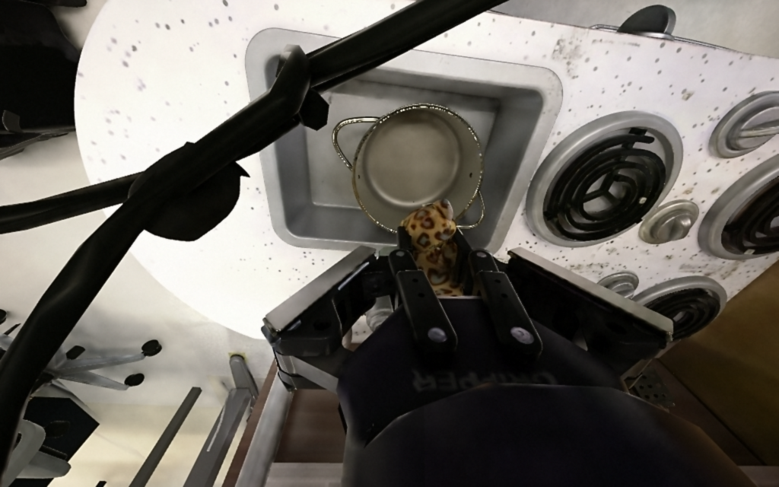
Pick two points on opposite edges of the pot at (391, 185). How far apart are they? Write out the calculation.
Actual size ≈ 12.9 cm
Edge pixels: (351, 172), (484, 163)
Size in pixels = √((484 − 351)² + (172 − 163)²) = 133 px
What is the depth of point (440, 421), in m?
0.038
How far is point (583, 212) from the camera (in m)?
0.237
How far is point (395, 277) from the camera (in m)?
0.106
